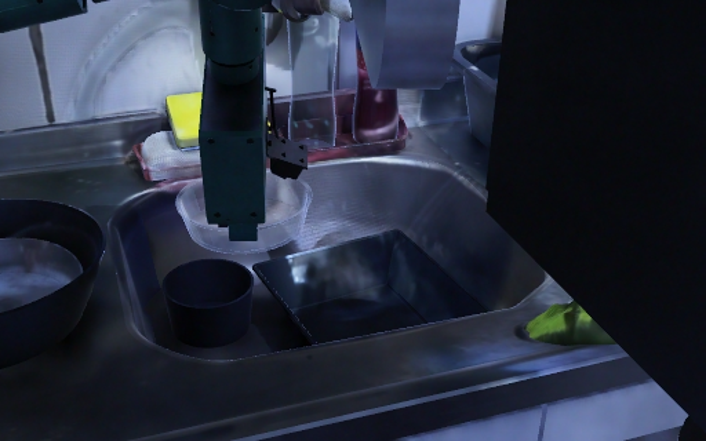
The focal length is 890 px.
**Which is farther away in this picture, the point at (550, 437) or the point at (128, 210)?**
The point at (128, 210).

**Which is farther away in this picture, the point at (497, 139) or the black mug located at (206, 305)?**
The black mug located at (206, 305).

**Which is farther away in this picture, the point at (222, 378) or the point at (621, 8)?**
The point at (222, 378).

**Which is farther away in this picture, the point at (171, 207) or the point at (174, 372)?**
The point at (171, 207).

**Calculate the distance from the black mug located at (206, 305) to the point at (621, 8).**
Roughly 31.3 inches.

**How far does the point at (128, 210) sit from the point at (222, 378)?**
Roughly 12.2 inches.

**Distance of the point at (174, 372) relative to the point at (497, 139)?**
Roughly 16.9 inches.

